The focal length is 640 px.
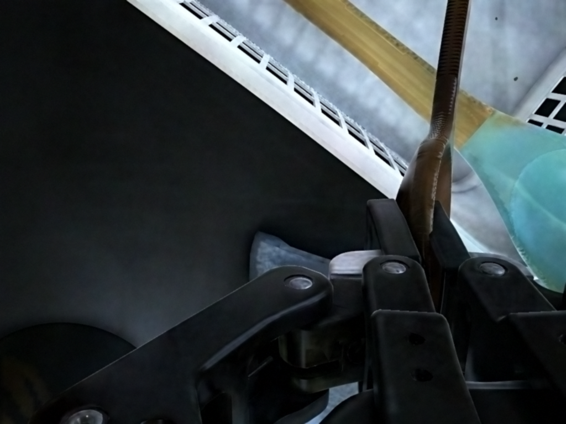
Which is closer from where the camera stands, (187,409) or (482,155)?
(187,409)

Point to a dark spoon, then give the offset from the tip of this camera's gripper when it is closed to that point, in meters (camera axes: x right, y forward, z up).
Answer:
[437,155], offset (0.007, -0.012, 0.019)

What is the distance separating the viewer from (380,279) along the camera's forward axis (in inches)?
4.64

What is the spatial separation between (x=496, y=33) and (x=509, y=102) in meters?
0.038

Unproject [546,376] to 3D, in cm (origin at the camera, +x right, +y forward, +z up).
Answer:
(3.6, 8.8, -2.3)

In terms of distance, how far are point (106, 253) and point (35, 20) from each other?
130 mm

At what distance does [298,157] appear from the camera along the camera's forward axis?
14.11 inches

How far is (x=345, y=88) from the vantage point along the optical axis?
350 mm

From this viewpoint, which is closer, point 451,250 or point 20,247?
point 451,250

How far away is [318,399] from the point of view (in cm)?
12.2

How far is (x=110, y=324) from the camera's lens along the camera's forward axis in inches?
14.76

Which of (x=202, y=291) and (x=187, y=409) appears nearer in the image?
(x=187, y=409)

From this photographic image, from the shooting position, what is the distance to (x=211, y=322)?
0.344ft

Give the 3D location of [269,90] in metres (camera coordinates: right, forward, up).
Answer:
(-0.005, 0.236, 0.045)

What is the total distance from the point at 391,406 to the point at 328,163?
0.285m

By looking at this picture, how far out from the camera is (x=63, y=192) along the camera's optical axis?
35.6 cm

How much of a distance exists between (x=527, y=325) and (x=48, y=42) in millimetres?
308

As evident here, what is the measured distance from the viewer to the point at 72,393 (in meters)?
0.088
